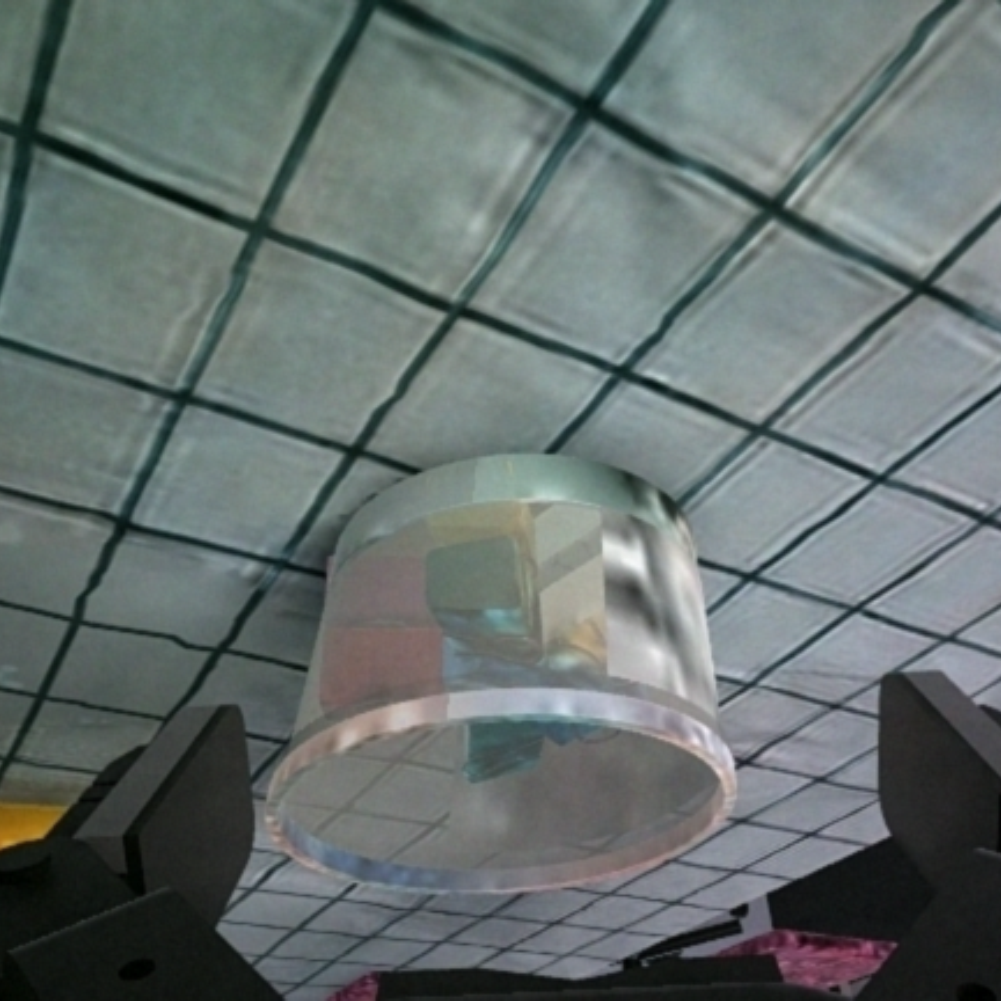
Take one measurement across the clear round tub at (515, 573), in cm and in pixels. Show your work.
Actual size ≈ 8.5 cm
Edges: (326, 597), (702, 585)
Apparent size = sqrt((702 - 326)^2 + (597 - 585)^2) = 376 px
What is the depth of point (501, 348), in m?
0.214
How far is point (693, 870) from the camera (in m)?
0.476
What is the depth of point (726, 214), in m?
0.191
